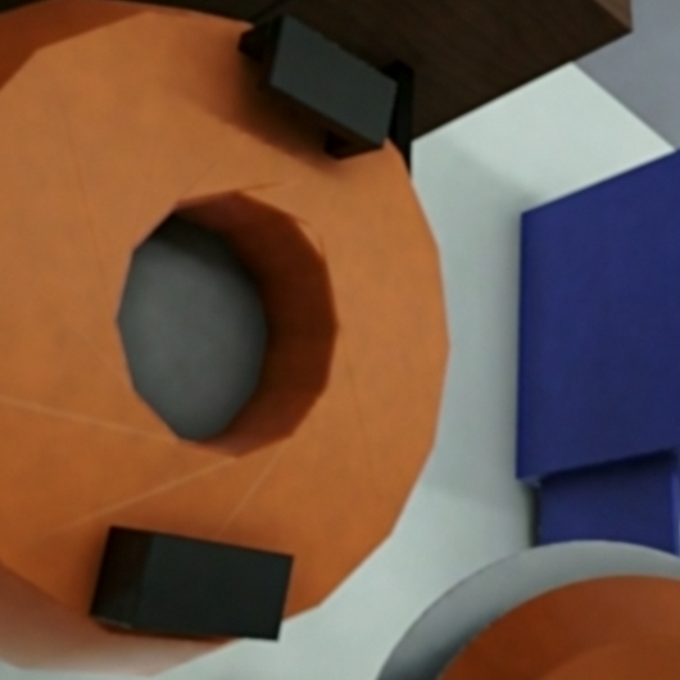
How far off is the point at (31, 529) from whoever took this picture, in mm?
About 141 millimeters.
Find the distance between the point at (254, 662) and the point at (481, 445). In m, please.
About 0.134 meters.
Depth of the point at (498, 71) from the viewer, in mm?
About 253 millimeters.
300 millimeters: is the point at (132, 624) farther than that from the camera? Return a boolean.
False
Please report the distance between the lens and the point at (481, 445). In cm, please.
About 39.8 centimeters.
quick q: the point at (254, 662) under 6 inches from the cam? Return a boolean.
False
